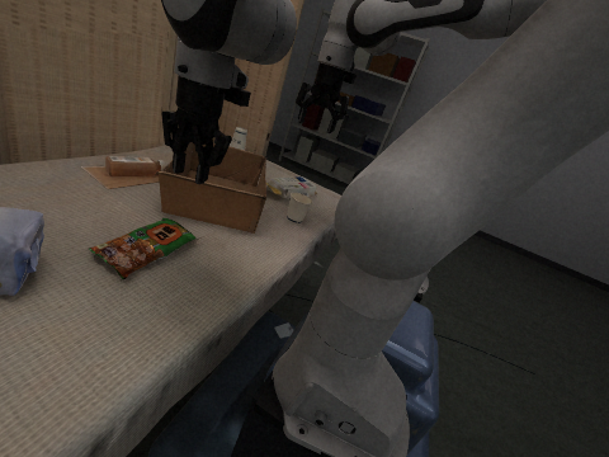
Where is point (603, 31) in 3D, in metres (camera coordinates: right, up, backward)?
(0.194, 0.128, -0.204)

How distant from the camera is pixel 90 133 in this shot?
101.2cm

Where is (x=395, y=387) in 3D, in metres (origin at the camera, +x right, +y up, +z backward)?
(0.126, -0.224, -0.430)

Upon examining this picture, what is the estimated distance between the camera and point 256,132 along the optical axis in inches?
60.22

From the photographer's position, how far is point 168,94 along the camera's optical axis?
110.8 cm

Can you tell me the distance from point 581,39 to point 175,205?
0.777 metres

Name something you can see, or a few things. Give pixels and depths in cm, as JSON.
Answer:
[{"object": "green snack bag", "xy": [135, 246], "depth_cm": 60.2}, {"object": "white paper cup", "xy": [302, 207], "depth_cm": 93.5}]

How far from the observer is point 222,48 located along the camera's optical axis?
1.197 feet

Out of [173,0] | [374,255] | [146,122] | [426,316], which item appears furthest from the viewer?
[146,122]

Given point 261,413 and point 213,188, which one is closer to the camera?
point 261,413

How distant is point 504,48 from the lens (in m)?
0.250

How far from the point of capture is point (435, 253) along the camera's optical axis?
0.767 ft

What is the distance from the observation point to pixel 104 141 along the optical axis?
1.052 meters

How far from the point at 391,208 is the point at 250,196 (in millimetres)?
595

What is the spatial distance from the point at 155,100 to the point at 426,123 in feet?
3.664

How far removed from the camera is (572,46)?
0.698 ft

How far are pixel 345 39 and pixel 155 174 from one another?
68.7 centimetres
